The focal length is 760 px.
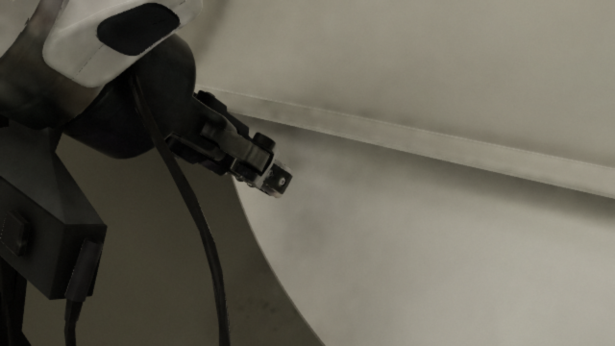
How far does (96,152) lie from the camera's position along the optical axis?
1.933 metres

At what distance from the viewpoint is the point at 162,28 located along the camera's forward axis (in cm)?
32.3

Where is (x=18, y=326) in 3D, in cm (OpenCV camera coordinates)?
(-16.1, 8.6, 42.2)

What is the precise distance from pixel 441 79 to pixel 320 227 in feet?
0.408

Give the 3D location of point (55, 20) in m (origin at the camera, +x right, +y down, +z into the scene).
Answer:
(-0.105, -0.064, 0.317)

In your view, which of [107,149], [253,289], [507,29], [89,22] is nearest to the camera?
[89,22]

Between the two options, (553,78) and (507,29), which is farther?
(507,29)

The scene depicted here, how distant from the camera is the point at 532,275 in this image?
0.408 metres

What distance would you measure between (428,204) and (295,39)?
18.6cm

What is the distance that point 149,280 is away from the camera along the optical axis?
1.645m

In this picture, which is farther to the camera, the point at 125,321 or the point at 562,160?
the point at 125,321

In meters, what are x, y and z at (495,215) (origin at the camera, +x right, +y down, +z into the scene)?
(0.108, 0.025, 0.434)

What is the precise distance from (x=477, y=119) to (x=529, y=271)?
0.100 m

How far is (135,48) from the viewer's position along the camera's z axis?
0.329 m

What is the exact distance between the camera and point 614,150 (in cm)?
40.3

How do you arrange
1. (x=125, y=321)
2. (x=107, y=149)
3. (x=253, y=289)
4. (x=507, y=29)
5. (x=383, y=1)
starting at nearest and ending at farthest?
(x=107, y=149) < (x=507, y=29) < (x=383, y=1) < (x=253, y=289) < (x=125, y=321)

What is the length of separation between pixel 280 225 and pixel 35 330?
4.807 ft

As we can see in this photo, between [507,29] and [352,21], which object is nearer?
[507,29]

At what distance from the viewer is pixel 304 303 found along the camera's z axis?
486 millimetres

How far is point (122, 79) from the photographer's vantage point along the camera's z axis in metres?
0.354

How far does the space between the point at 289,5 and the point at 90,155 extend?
1.454m

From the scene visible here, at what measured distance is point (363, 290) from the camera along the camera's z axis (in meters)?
0.464

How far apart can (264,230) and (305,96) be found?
0.332 ft
